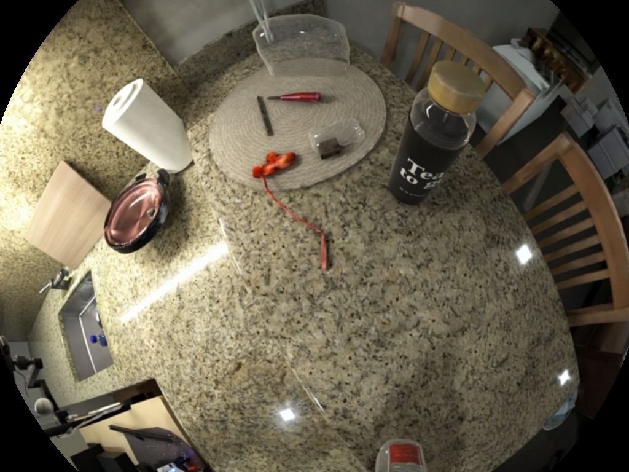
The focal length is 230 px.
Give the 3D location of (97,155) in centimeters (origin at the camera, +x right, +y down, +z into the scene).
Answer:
(-67.3, -24.9, 45.4)

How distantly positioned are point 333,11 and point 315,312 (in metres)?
0.83

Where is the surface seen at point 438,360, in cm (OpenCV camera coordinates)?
(19.3, 19.3, 28.4)

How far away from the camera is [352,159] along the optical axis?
371mm

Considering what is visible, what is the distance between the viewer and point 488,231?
0.31 m

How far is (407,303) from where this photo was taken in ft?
1.03

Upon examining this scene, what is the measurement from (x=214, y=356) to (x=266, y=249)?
1.041 feet

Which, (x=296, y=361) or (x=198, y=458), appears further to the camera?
(x=198, y=458)

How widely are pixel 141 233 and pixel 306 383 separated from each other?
1.588ft

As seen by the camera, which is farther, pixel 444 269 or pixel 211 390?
pixel 211 390

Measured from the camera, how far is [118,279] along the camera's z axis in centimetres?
54.7

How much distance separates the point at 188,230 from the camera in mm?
533

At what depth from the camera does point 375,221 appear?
34.8 cm

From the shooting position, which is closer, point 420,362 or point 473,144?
point 420,362

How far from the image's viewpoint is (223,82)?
0.49 metres

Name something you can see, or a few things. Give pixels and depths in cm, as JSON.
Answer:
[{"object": "chair", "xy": [554, 149], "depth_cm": 27.2}, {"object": "paper towel roll", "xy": [163, 129], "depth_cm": 43.3}, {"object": "cutting board", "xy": [80, 211], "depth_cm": 49.1}, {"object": "clear plastic packaging", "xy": [329, 136], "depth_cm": 35.4}, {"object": "clear plastic container", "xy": [296, 47], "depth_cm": 35.5}, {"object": "glass bottle", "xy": [434, 132], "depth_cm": 17.5}]

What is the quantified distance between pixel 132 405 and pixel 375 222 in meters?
1.02

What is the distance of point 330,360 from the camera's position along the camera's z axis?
312 mm
